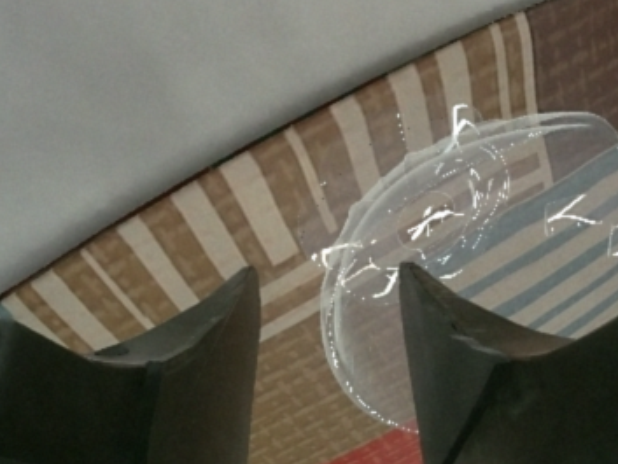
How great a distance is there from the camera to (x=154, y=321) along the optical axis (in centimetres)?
19.2

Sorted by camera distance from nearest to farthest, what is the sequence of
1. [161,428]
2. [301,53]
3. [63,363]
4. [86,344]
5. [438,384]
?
[63,363], [161,428], [438,384], [301,53], [86,344]

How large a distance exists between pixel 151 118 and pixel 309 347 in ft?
0.412

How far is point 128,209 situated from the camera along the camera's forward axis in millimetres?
174

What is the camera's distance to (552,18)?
16.9 cm

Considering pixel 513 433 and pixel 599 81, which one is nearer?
pixel 513 433

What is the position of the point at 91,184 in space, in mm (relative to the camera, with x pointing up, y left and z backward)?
(17, 82, -167)

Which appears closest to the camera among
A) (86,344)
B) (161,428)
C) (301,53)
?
(161,428)

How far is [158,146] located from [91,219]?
0.040m

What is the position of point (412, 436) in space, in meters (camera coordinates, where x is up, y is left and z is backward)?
(-0.128, -0.063, -0.274)

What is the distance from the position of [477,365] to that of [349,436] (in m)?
0.215

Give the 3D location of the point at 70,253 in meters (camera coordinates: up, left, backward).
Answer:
(-0.009, 0.096, -0.176)

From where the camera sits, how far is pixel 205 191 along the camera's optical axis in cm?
17.0

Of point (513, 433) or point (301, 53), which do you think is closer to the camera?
point (513, 433)

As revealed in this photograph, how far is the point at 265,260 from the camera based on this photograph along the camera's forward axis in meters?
0.192

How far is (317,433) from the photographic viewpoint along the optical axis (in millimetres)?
251

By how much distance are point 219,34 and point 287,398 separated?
174 mm

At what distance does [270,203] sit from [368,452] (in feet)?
0.588

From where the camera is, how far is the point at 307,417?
243 mm

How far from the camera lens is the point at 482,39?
0.547 feet

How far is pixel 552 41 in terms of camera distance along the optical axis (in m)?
0.174

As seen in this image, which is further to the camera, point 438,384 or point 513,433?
point 438,384

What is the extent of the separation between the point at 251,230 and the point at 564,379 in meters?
0.150
